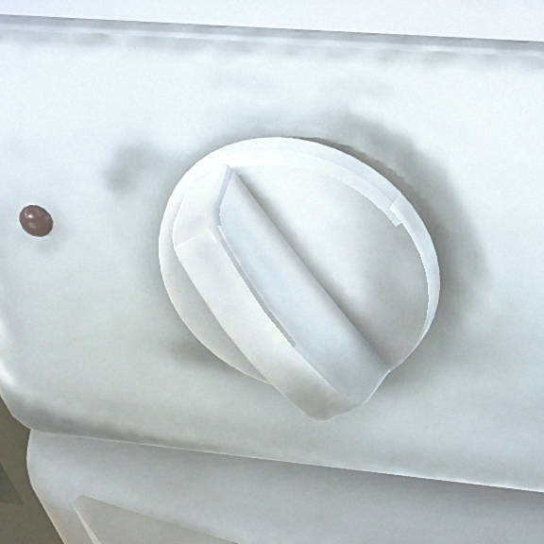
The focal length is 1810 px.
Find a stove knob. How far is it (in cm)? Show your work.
Location: (363, 269)
Edges: (182, 177), (412, 350)
Apparent span = sqrt((412 - 182)**2 + (350 - 177)**2) = 288 px
Real span ~ 5.4 cm
Distance = focal length * real span / apparent span = 1810 * 5.4 / 288 = 33.9 cm
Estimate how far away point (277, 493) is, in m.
0.400
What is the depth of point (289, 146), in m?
0.331
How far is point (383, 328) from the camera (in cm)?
34.3
